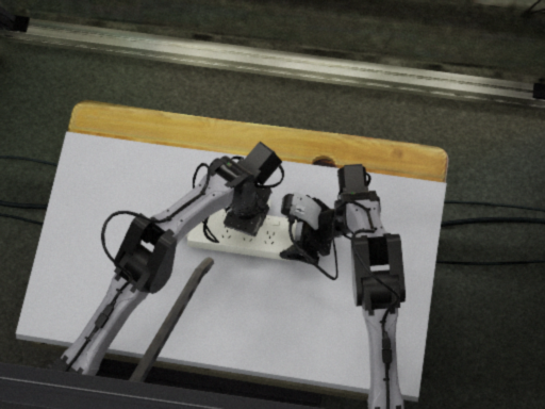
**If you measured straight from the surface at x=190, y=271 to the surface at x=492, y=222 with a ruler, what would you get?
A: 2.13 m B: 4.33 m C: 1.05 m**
C

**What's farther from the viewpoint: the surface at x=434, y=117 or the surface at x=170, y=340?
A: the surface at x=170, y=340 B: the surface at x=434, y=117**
B

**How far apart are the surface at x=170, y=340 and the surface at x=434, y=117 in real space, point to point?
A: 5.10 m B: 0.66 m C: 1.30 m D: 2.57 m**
C

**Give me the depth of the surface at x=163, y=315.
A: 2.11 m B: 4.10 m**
B

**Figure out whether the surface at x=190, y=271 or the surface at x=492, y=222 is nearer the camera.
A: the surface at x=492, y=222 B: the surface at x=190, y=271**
B

